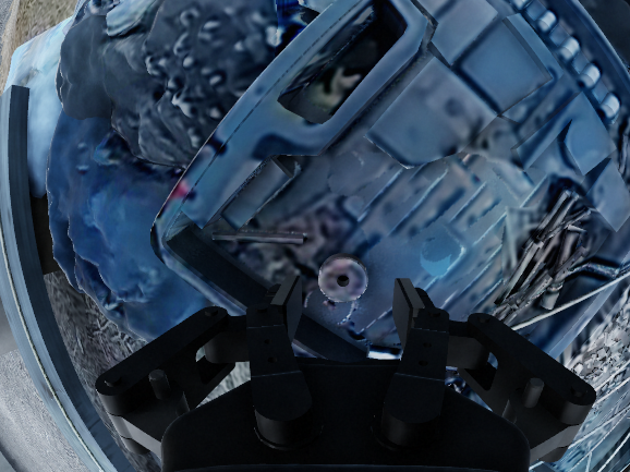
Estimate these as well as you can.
How would you describe where the washer is, relative to the fingers, on all three gripper axes, in centimetres?
Answer: left by 0.2; up by 0.1; forward by 4.2
What's the left-right separation from the fingertips to the blue-grey plank seen at (x=33, y=274), in centimetres?
Answer: left by 34.7
Which is closest to the gripper fingers — point (x=446, y=31) or point (x=14, y=185)?
Answer: point (x=446, y=31)
Could you tell me how far to the left or right point (x=182, y=116) is from the fingers, in centimetres?
Answer: left by 11.3
What advance is still needed to bring the fingertips level with the blue-grey plank seen at (x=33, y=274), in centimetres? Leave out the unit.
Answer: 5.3
